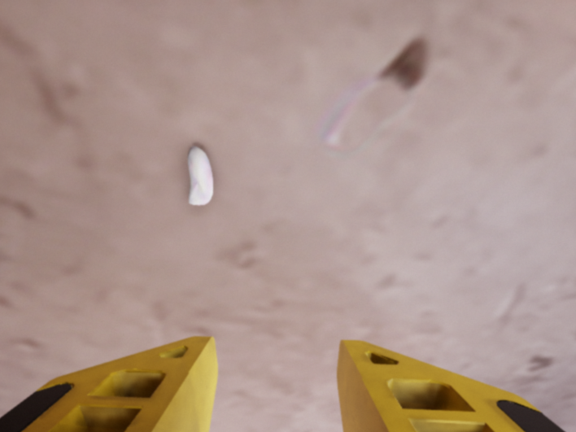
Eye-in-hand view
if the hand moves 3.9 cm straight ahead, does it still fall short of the small white scrap
Yes or no?
Yes.
Determine how far the end effector tips are from point (346,2). In cm, please.
11.8
Forward distance along the tool axis, fingertips to point (386,261), in cm?
8.9
Give me the depth of point (436,102). In cm, please.
14.3
quick check: the small white scrap left or right of the tool tip
left
How far to the side of the end effector does point (386,261) lie, in cm? Count right as positive.
5.1
To center the gripper on point (436,102), go left or right?
right
